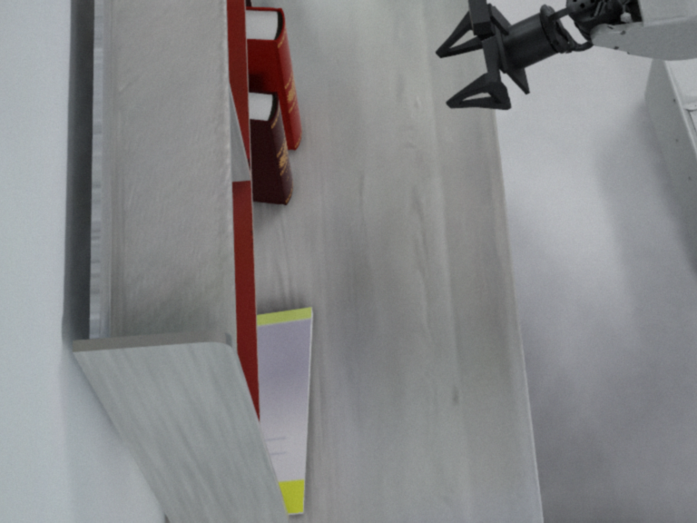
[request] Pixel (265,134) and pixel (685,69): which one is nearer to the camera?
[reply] pixel (265,134)
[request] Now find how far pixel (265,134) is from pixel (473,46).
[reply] 0.30m
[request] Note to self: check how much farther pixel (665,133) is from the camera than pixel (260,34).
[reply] 0.87m
